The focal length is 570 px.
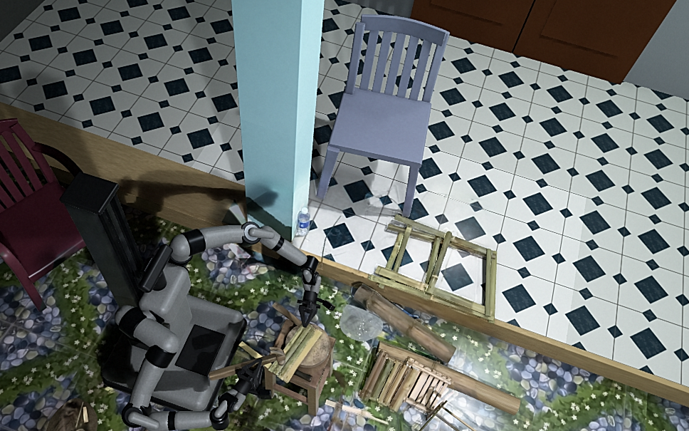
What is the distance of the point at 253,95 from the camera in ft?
6.92

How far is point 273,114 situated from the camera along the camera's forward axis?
2148 millimetres

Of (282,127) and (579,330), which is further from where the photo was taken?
(579,330)

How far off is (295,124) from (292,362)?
91.5cm

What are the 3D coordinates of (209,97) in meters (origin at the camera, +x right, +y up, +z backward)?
(-0.792, 0.687, -3.337)

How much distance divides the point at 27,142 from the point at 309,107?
1304 mm

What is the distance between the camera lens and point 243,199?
116.01 inches

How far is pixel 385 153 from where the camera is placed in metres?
2.63

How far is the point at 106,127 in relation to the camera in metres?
3.13

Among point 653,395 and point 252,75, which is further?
point 653,395

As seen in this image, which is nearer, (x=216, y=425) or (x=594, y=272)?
(x=216, y=425)

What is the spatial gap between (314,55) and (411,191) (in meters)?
0.98

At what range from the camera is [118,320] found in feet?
6.27

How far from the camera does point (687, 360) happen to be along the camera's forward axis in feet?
8.81

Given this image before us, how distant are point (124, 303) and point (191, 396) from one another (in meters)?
0.51

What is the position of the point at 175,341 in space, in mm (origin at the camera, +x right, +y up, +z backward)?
(-571, -425, -1885)

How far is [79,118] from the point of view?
3149mm
